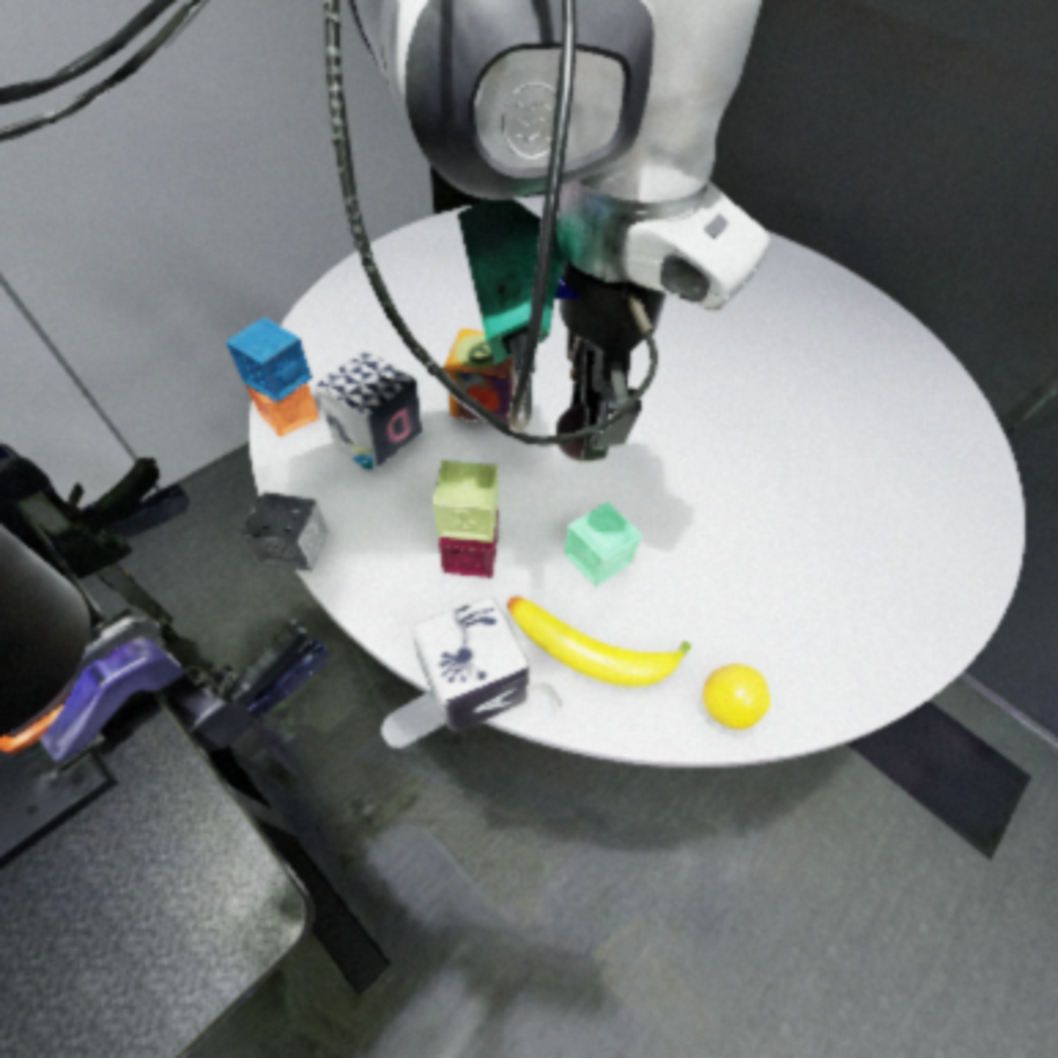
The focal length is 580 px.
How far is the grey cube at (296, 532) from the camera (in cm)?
56.5
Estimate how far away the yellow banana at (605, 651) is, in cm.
54.8
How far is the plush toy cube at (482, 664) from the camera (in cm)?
51.8
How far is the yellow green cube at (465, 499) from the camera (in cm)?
55.7
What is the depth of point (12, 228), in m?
1.00
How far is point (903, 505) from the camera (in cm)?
70.7
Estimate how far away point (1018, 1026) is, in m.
1.07
